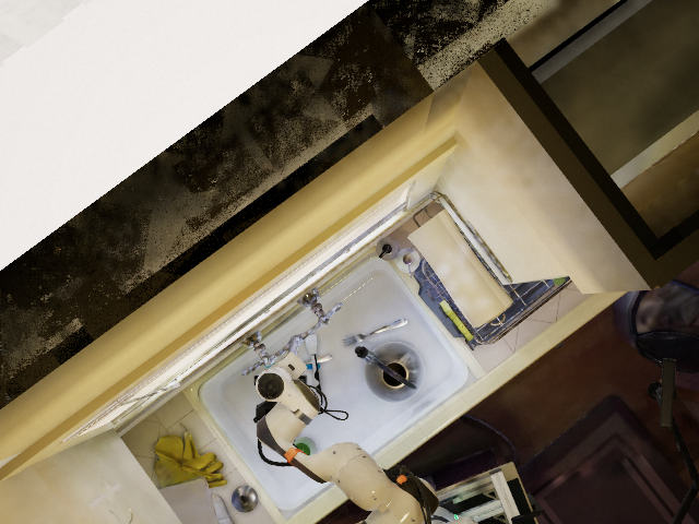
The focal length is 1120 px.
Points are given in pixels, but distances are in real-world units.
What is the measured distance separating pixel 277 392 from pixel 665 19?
4.197 ft

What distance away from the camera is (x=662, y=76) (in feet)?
7.282

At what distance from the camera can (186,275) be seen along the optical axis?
1.401 m

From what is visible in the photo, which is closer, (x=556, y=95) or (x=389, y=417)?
(x=556, y=95)

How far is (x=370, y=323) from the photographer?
3.546 metres

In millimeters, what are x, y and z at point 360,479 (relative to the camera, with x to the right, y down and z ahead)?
(27, 512, 2631)

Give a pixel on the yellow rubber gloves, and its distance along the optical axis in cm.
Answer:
[170,445], 334.5 cm

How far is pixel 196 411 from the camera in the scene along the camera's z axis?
337.7 centimetres

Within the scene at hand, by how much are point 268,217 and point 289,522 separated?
2108 millimetres

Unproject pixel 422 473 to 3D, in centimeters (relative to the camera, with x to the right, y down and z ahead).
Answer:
(27.6, 80.4, 426.0)

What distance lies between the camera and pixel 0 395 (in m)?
1.383

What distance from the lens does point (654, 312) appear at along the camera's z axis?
3688mm

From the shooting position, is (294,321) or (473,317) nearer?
(473,317)

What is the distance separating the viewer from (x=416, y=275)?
3.267 m

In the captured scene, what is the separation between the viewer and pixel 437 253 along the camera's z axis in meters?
2.734

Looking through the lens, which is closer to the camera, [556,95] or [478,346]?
[556,95]

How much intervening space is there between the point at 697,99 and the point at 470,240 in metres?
0.921

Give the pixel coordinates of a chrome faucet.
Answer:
(312, 302)

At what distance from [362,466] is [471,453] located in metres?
1.681
